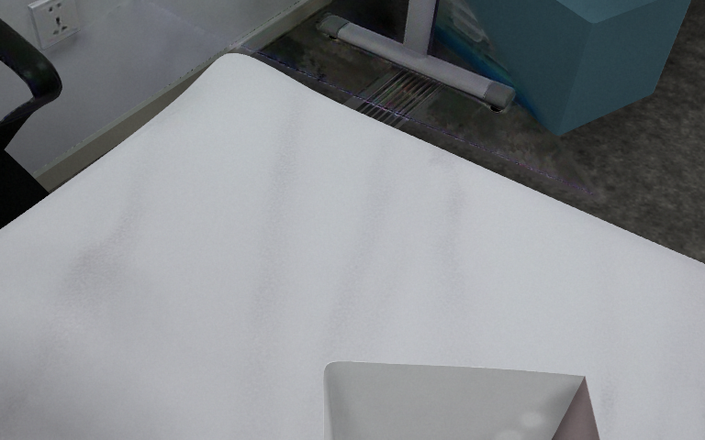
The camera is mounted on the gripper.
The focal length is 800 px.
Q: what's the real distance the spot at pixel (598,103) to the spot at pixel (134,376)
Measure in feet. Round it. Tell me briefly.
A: 5 ft
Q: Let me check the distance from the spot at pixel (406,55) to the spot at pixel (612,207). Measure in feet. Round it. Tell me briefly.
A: 2 ft or so.
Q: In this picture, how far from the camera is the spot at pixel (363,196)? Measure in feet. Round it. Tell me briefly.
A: 2 ft, roughly.
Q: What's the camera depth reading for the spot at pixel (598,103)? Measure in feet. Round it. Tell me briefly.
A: 6 ft from the camera.
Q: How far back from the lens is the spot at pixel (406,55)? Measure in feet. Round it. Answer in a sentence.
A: It's about 6 ft away.
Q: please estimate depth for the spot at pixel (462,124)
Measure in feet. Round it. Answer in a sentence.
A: I'd say 6 ft.
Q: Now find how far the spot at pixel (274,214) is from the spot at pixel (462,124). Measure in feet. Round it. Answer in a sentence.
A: I'd say 4 ft.
